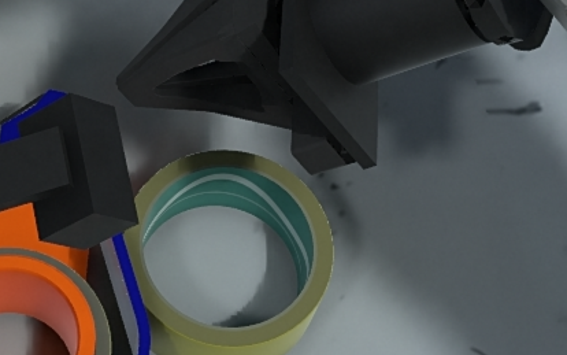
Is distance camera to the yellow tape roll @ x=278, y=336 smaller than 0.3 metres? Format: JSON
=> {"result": false}
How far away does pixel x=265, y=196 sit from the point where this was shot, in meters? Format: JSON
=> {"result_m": 0.723}
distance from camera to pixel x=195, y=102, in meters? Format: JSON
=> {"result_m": 0.643}
